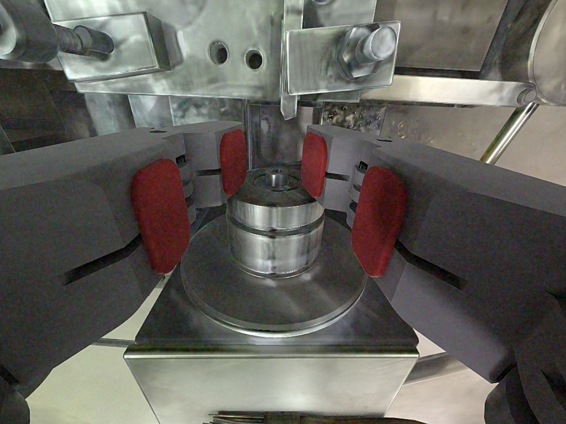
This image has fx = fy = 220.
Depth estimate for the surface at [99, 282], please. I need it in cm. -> 4.7
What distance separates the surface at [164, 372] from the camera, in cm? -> 11.9
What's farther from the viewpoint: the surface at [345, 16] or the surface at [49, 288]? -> surface at [345, 16]
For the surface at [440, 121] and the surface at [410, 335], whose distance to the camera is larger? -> surface at [440, 121]
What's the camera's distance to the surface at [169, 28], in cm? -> 12.5
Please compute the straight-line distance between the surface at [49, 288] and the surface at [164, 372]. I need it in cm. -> 10.9
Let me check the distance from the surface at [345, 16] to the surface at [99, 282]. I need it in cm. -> 16.6
